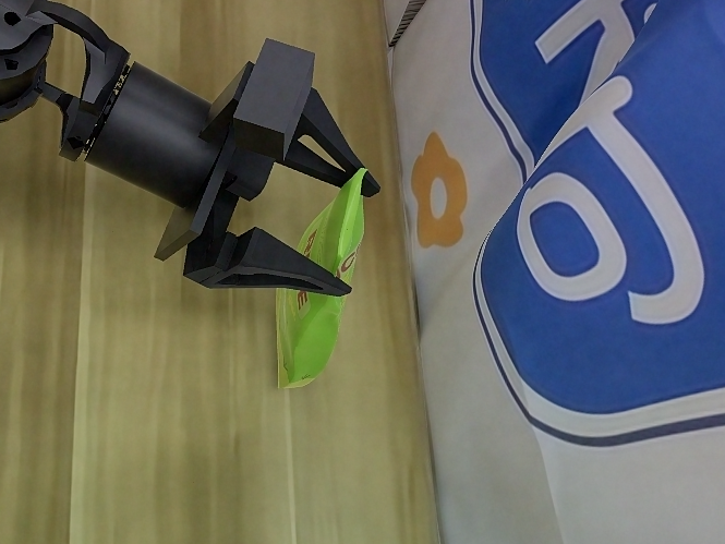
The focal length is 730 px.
Question: What is the Euclidean distance between point <257, 502> and point <124, 442>? Answer in centimetres.
Answer: 11.7 cm

Question: How much is the distance from the green rice bag at <305, 350> to point <109, 210>? Answer in centimetres.
Answer: 23.9 cm

Question: Is the camera closer to point <34, 29> than to the green rice bag at <305, 350>?
Answer: Yep

Question: Using depth, how far is point <360, 367> from point <210, 403>? Answer in centimetres.
Answer: 13.4 cm

Question: How far is point <34, 29> away from point <22, 346>? Answer in centimetres.
Answer: 33.2 cm

